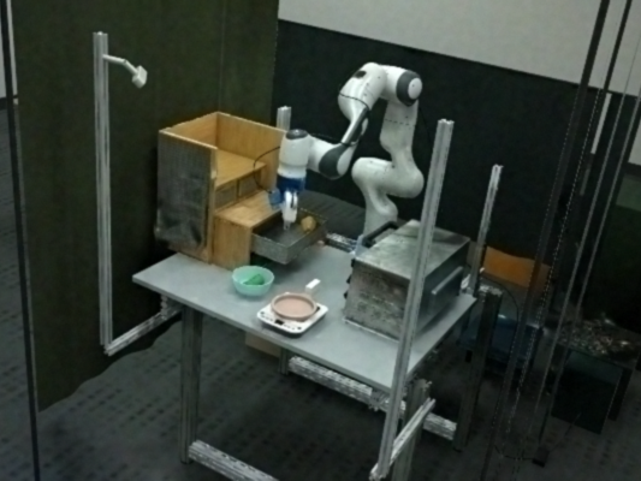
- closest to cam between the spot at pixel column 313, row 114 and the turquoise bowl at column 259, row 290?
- the turquoise bowl at column 259, row 290
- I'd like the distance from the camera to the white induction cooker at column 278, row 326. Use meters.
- 2.15 m
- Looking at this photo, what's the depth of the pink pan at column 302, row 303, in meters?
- 2.27 m
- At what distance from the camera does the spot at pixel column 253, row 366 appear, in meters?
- 3.49 m
